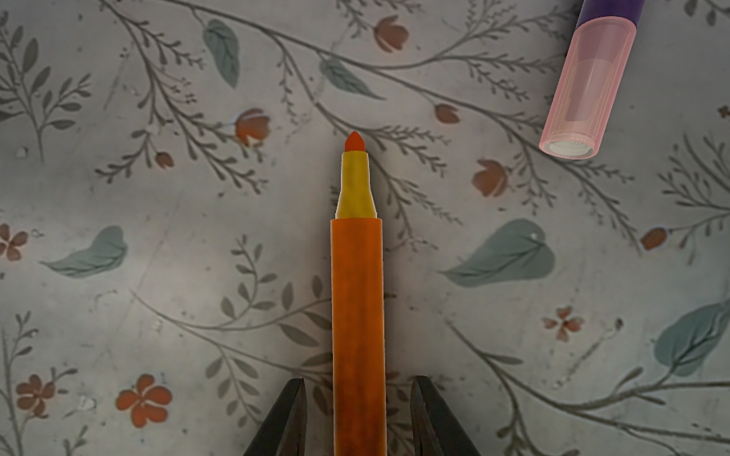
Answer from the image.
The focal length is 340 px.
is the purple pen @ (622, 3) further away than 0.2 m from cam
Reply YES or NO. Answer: NO
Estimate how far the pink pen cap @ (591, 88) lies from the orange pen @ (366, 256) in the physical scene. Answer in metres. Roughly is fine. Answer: 0.07 m
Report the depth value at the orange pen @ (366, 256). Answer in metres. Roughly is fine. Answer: 0.09 m
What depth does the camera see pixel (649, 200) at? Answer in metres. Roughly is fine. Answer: 0.11 m
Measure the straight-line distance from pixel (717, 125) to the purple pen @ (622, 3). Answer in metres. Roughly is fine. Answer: 0.05 m
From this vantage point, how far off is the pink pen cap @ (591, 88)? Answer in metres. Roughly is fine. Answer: 0.09 m
